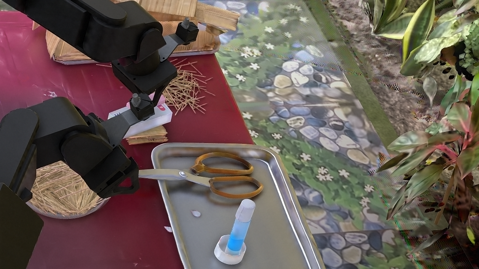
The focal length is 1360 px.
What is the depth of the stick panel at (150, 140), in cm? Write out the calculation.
True size ~ 6.7 cm
Endpoints: (127, 141), (167, 140)
Size in pixels = sqrt((167 - 127)**2 + (141 - 140)**2) = 40 px
Depth = focal length * true size / size in pixels = 1360 * 6.7 / 40 = 227.8 cm
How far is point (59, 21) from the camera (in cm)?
198.3
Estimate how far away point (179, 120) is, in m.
2.23
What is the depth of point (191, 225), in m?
2.05
